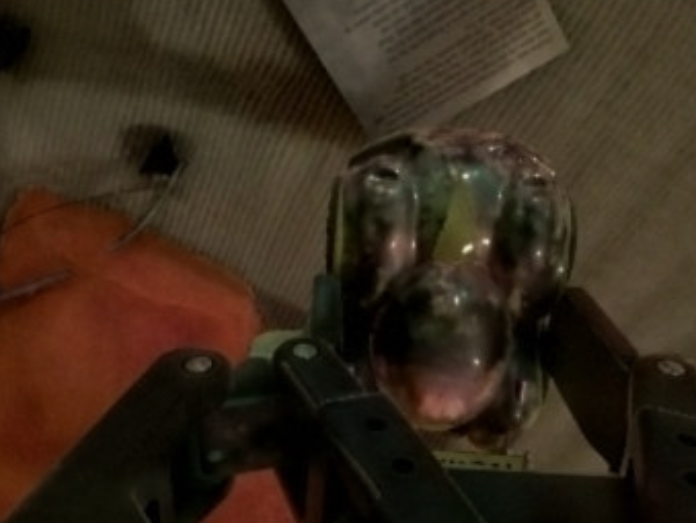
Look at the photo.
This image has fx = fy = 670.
(1) In this picture, how far from the camera is the point at (448, 359)? (Unit: mm) Don't use digits.
Solution: one hundred forty-six millimetres
(2) How far from the camera would you say the book at (446, 11) is? (Unit: mm) Don't use digits.
Solution: three hundred twenty-six millimetres
(3) What's the distance to the point at (530, 234) from the camera position? (Unit: mm) Don't use digits.
Solution: one hundred forty-eight millimetres
(4) Distance of the point at (575, 347) from the lens? (Unit: mm) Don't use digits.
Solution: one hundred forty-nine millimetres
(5) i need the depth for the point at (226, 435)
(Unit: mm) Don't use digits.
Solution: one hundred fourteen millimetres
